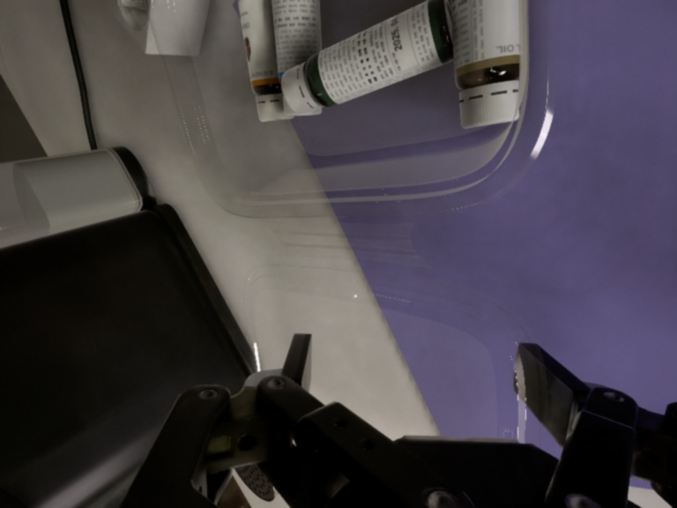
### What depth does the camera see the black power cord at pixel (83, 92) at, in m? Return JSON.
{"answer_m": 0.41}

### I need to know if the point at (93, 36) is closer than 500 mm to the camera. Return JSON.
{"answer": true}

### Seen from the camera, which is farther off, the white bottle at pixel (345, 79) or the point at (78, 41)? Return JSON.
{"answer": "point at (78, 41)"}

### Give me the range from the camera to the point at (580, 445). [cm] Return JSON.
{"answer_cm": 8}

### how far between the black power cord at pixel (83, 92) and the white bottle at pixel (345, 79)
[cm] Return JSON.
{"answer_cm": 40}

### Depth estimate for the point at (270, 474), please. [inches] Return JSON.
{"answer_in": 4}

